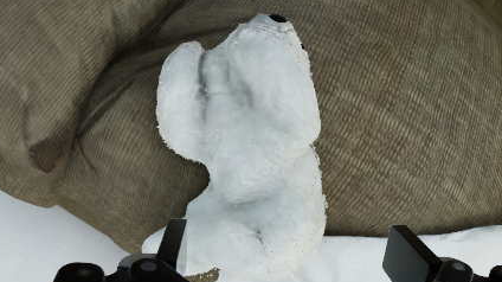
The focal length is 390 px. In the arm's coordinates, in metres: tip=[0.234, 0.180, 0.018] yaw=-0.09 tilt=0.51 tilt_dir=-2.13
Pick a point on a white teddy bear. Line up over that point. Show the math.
White teddy bear: pixel (275, 115)
Going straight down, the gripper lands at: (303, 148)
Gap right in the picture ~ -0.019 m
Gap up in the picture ~ 0.017 m
Picture right, in the arm's axes = (cos(yaw), sin(yaw)) = (cos(-0.09), sin(-0.09)) = (0.996, -0.090)
Picture up, in the arm's axes = (-sin(yaw), cos(yaw)) = (0.090, 0.996)
Move = gap right * picture right + gap up * picture up = -0.019 * (0.996, -0.090) + 0.017 * (0.090, 0.996) = (-0.017, 0.019) m
Target = tip + move = (0.234, 0.180) + (-0.017, 0.019) = (0.217, 0.199) m
Distance to move = sqrt((-0.017)**2 + 0.019**2) = 0.025 m
Already lined up (within 0.02 m)? 0.025 >= 0.02, so no
